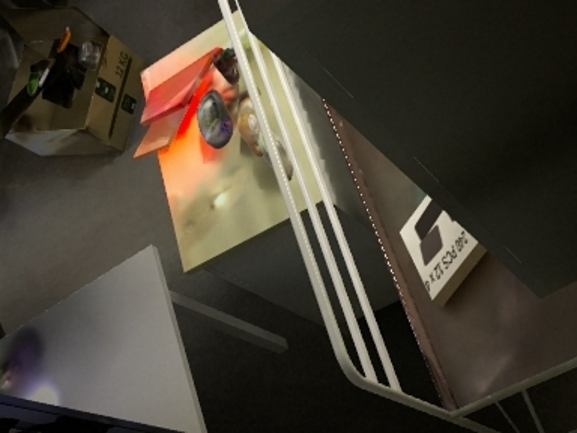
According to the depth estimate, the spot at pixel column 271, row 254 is 86.9 inches from the camera.
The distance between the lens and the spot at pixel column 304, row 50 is 24.7 inches.
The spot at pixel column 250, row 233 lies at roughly 81.2 inches from the camera.
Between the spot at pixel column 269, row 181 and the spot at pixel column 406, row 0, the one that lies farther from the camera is the spot at pixel column 269, row 181.
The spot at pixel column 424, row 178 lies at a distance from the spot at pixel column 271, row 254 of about 54.7 inches.
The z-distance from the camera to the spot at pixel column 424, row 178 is 32.9 inches.
